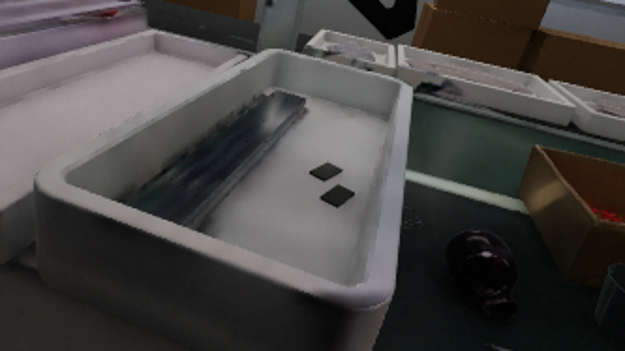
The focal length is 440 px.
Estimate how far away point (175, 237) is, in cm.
18.3
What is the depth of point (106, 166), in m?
0.246
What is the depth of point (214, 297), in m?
0.183
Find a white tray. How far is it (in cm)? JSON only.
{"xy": [250, 288], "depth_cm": 17.5}
